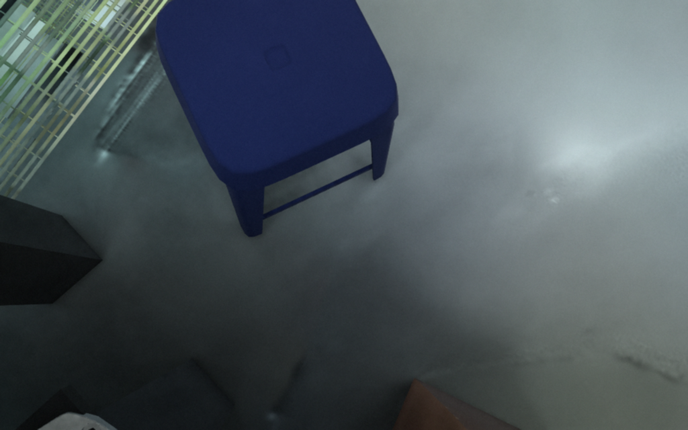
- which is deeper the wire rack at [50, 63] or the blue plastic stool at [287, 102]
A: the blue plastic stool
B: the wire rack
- B
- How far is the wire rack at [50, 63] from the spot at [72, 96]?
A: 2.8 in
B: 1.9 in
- A
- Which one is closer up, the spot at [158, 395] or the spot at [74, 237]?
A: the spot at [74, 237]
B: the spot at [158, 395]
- B
